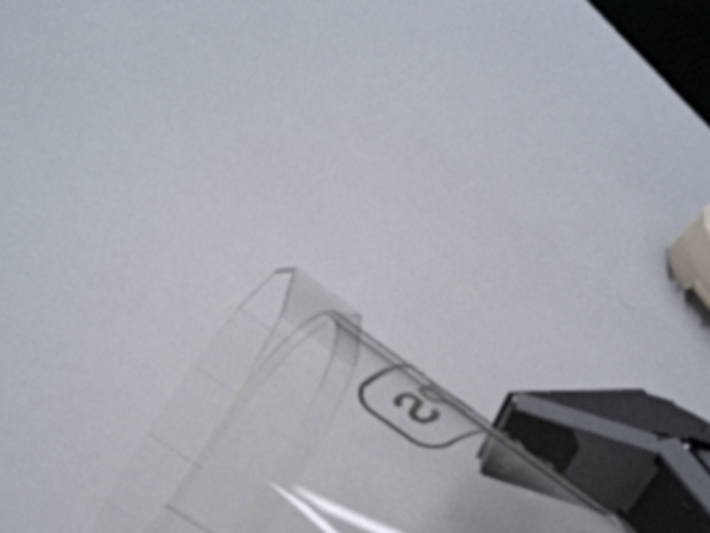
Depth reading at the surface at (188,33)?
Answer:
346 mm
I'd like the distance from the camera to the surface at (9,501).
Answer:
182 mm
Between the surface at (574,210) and the surface at (230,51), which is at greater depth?
Answer:
The surface at (574,210)
between the surface at (409,357) and the surface at (501,109) which is further from camera
Answer:
The surface at (501,109)
Tell me the distance from the viewpoint to the surface at (41,527).
Answer:
183 mm
Distance between the surface at (230,51) and the surface at (9,501) please
Answer:
221 mm
